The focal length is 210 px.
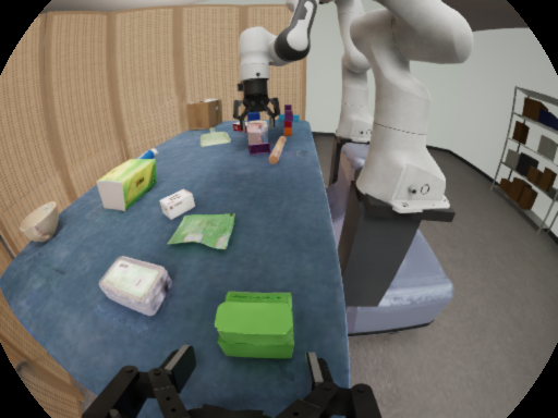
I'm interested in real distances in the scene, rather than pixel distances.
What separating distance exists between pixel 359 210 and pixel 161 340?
1.289 ft

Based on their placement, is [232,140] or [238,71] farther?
[238,71]

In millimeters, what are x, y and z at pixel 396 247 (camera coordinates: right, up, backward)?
(262, -86, -422)

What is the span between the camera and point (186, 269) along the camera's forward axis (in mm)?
264

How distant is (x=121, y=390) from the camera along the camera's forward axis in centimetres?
6.1

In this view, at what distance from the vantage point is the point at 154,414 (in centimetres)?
10.3

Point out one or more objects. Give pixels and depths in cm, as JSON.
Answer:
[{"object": "brown cardboard box", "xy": [199, 114], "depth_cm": 101.6}, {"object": "green block", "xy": [262, 335], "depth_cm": 14.0}, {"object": "green packet", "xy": [217, 228], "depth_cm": 33.4}, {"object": "small white box", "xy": [172, 208], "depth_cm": 35.5}]

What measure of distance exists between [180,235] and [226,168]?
29.8cm

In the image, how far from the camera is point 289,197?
42.6 centimetres

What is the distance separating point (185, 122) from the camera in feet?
4.644

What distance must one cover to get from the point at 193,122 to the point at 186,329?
111.1 centimetres

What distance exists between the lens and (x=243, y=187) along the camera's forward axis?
464mm

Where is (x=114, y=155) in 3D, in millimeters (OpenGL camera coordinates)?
(-1108, 365, -1112)

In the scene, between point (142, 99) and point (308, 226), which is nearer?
point (308, 226)

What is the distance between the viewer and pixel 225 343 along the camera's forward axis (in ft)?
0.488

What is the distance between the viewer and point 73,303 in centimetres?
18.2

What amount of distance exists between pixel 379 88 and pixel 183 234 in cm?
41.9

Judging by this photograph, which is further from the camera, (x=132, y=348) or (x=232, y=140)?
(x=232, y=140)
